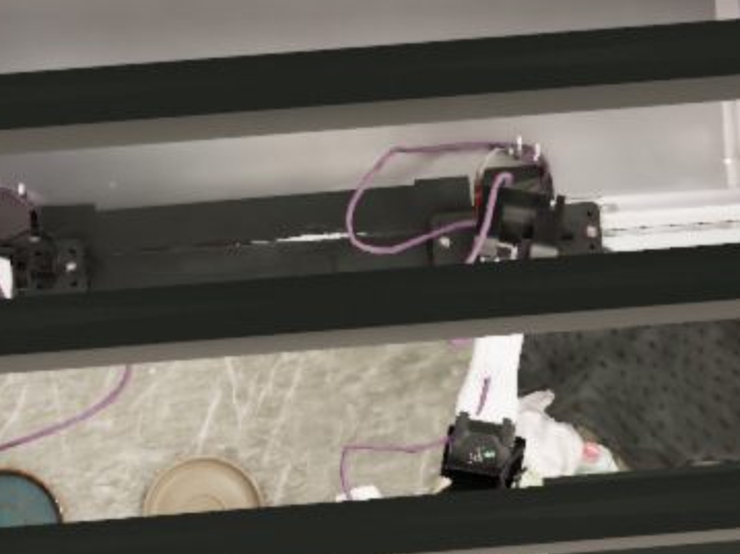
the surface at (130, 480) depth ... 4.4 m
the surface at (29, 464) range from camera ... 4.4 m
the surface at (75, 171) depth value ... 4.5 m
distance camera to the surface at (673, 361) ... 4.4 m
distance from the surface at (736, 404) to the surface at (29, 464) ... 0.8 m
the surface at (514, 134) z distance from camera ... 4.5 m
